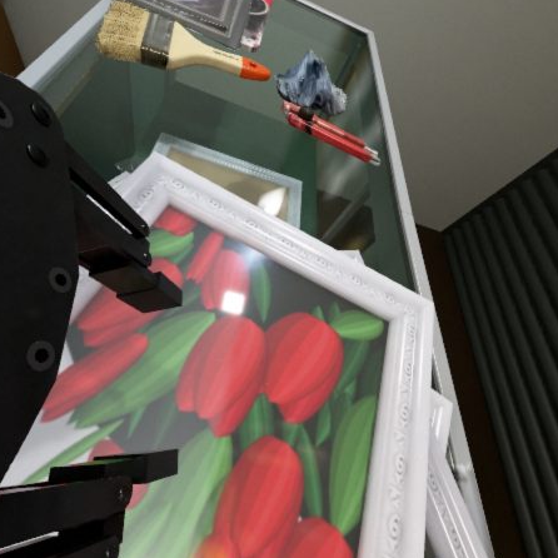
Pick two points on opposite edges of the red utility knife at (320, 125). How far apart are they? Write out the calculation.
Physical size ~ 15.8 cm
Edges: (281, 106), (377, 154)
Apparent size = sqrt((377 - 281)**2 + (154 - 106)**2) = 107 px
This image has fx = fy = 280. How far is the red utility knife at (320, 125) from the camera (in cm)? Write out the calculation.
Depth = focal length * physical size / apparent size = 280 * 15.8 / 107 = 41.3 cm
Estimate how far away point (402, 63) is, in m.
1.378
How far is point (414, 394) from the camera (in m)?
0.188
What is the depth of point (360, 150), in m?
0.400
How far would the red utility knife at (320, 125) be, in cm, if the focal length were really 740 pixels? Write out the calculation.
Depth = focal length * physical size / apparent size = 740 * 15.8 / 107 = 109.3 cm
